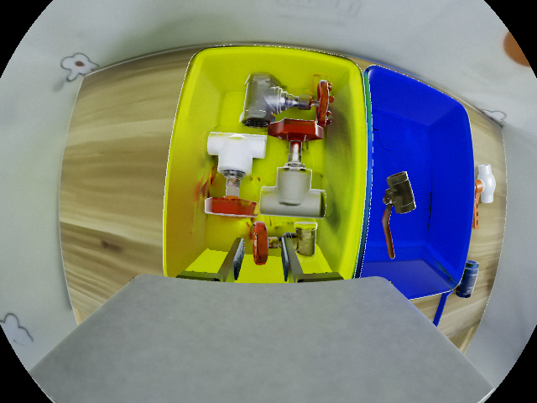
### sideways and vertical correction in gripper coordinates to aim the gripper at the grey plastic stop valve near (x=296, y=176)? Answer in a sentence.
The in-plane displacement from the gripper axis to the grey plastic stop valve near (x=296, y=176) amounts to 3.4 cm right and 7.0 cm up.

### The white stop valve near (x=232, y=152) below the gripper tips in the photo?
No.

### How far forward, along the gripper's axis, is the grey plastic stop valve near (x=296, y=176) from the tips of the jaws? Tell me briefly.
Close to 1.1 cm.

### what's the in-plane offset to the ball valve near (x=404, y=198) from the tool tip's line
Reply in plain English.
Needs 17.6 cm right and 4.7 cm up to point at the ball valve near (x=404, y=198).

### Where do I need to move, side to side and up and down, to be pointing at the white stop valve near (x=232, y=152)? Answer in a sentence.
Shift it 3.2 cm left and 9.5 cm up.

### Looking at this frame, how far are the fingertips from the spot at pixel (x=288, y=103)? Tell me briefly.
approx 15.9 cm

